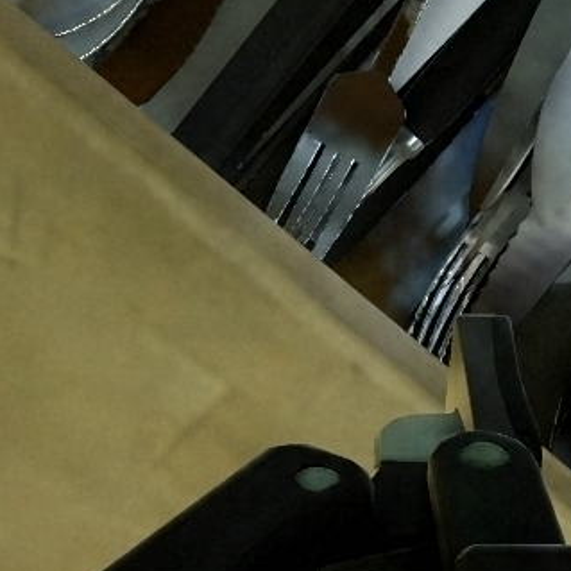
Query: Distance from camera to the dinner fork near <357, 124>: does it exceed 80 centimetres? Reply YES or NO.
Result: NO.
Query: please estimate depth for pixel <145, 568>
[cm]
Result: 10.2
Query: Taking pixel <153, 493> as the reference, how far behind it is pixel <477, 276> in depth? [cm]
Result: 16.6
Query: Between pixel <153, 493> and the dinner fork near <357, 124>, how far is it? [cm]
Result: 17.5
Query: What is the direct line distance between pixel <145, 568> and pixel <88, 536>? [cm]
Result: 12.9
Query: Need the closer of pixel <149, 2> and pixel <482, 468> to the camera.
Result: pixel <482, 468>
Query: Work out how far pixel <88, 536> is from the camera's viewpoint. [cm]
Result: 22.6
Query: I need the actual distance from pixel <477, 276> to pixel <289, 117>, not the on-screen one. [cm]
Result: 8.5
